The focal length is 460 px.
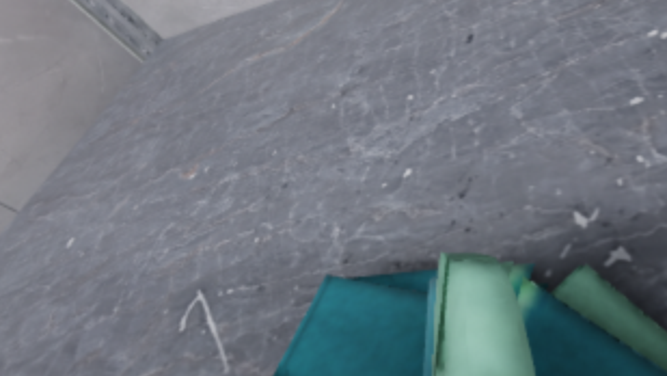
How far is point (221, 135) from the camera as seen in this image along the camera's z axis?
446mm

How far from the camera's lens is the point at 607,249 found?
184mm

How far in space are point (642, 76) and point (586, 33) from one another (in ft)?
0.184

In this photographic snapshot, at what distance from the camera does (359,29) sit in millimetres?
423

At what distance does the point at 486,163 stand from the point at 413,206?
0.049 m

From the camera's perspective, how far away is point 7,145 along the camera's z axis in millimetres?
668

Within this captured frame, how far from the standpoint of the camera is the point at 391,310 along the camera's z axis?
7.41 inches

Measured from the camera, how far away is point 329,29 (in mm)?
456

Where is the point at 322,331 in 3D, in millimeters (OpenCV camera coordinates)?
(0, 58, 207)

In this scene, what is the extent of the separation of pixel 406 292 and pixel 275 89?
0.973 ft

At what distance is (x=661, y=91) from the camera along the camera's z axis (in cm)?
20.4

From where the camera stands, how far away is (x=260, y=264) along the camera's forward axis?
12.38 inches

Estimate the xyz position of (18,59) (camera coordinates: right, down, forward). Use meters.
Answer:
(-0.374, -0.169, 0.678)

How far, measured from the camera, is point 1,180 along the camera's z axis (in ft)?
2.176

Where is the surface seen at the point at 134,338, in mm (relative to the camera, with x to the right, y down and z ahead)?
(-115, 91, 345)
